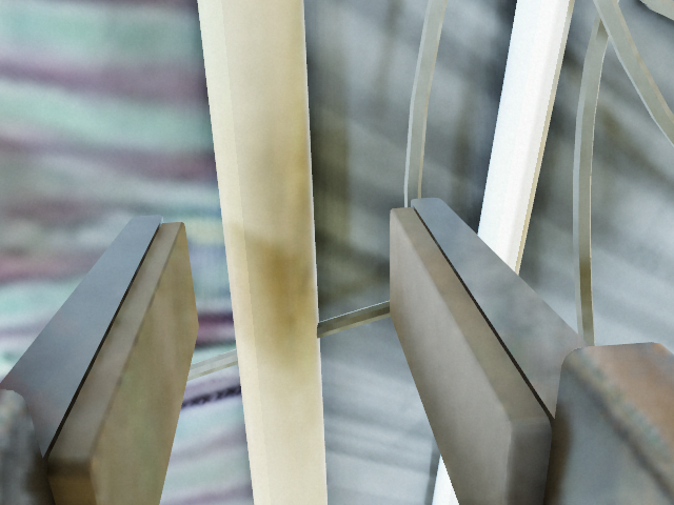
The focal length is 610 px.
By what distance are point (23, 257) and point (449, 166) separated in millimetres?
76

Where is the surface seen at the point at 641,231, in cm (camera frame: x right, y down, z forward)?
(5.6, -0.4, 11.5)

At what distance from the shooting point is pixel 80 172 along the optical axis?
10.1cm

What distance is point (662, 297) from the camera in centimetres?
12.2

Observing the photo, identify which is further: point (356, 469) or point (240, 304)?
point (356, 469)

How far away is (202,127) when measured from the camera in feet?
0.327

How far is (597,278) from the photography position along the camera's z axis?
118 millimetres

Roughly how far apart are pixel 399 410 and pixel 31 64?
0.093 meters

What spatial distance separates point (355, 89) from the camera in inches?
3.93

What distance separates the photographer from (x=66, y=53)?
93mm

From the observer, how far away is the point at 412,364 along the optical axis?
78mm

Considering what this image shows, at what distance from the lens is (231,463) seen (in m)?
0.129

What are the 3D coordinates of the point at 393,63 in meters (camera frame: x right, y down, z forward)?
(0.009, -0.030, 0.099)

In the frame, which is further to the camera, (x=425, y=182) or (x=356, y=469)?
(x=356, y=469)

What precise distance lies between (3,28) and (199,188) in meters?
0.038

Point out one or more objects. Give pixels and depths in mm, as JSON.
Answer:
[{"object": "long tan tube", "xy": [250, 156], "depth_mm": 88}, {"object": "white rod", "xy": [526, 120], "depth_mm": 95}]

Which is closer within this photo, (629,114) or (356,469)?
(629,114)
